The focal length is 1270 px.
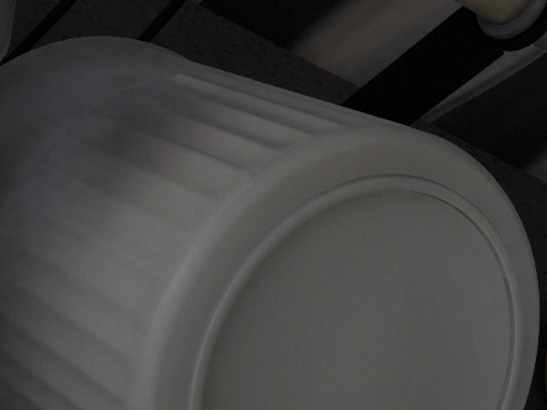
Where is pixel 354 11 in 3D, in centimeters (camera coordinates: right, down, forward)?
(3.1, -7.5, 49.1)

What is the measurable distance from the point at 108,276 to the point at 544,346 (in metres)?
0.34

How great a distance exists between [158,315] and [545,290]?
0.37 meters

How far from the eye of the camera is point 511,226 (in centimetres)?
20.2

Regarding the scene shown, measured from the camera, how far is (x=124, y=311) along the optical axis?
6.97 inches

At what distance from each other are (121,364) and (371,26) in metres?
0.33

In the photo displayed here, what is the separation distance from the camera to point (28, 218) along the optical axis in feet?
0.68

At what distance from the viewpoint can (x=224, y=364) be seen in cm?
17.6

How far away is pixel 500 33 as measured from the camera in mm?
240

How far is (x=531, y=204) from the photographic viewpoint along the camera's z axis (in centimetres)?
54.6

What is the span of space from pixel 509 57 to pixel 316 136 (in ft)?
1.03

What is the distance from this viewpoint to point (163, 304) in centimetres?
17.1

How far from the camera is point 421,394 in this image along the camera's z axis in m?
0.20

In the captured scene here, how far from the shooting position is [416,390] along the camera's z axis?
7.77 inches

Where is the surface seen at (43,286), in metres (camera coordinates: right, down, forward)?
(-0.035, 0.012, 0.197)

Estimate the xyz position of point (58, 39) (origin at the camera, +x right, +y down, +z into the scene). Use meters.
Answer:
(-0.068, -0.053, 0.411)
